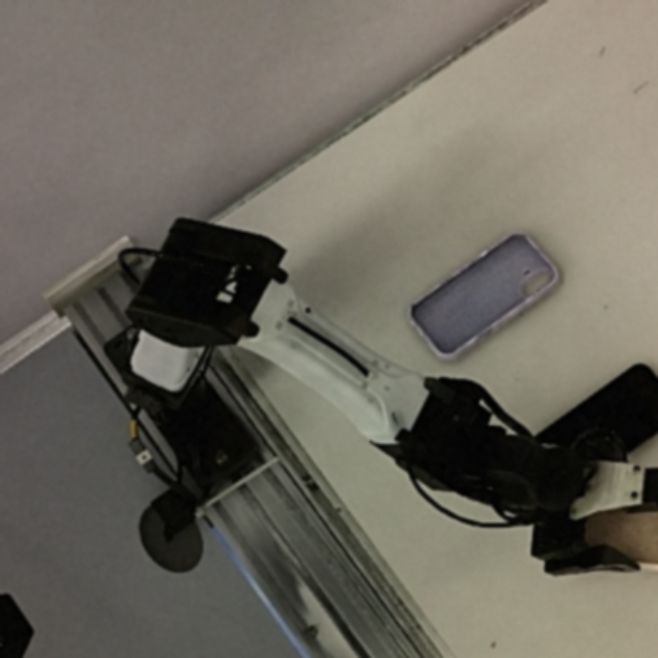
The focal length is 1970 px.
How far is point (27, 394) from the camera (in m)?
2.081
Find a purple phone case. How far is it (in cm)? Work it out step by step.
Pixel: (484, 298)
Endpoints: (423, 338), (542, 252)
Size in pixels = sqrt((542 - 423)^2 + (338 - 252)^2) = 147 px
True size: about 15.3 cm
Distance = focal length * true size / size in pixels = 1970 * 15.3 / 147 = 205.0 cm
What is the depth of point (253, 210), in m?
2.130
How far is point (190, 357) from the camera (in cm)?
178.6
